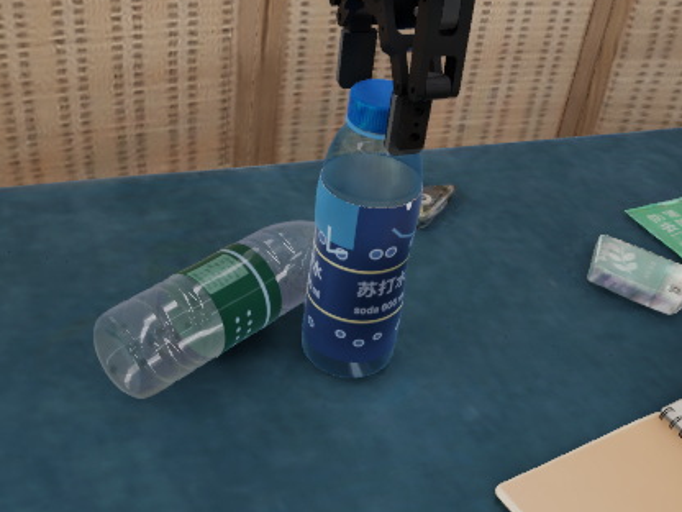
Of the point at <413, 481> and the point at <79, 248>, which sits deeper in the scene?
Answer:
the point at <79, 248>
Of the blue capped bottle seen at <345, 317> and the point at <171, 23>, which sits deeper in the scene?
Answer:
the point at <171, 23>
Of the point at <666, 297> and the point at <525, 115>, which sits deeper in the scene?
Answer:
the point at <525, 115>
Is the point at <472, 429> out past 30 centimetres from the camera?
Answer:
yes
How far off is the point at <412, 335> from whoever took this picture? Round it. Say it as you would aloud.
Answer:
sixty-seven centimetres
